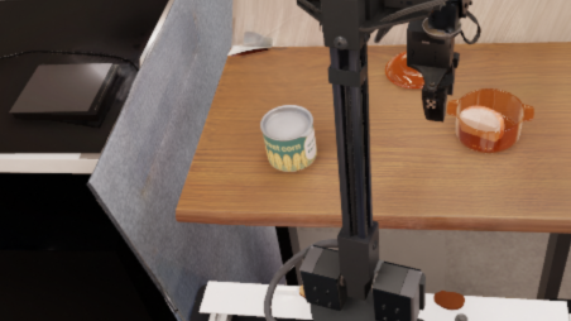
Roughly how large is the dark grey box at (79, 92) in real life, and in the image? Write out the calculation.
Physical size ~ 14.1 cm
Opposite edges: (25, 86), (116, 97)
Apparent size = sqrt((116 - 25)**2 + (97 - 86)**2) = 92 px
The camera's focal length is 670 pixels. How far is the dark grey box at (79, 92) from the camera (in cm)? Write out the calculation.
Distance from the camera = focal length * physical size / apparent size = 670 * 14.1 / 92 = 102.7 cm
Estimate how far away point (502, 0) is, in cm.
94.4
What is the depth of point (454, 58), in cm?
78.1
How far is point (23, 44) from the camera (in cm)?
110.5
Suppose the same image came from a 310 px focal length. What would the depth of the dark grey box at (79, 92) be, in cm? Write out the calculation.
Distance from the camera = focal length * physical size / apparent size = 310 * 14.1 / 92 = 47.5 cm
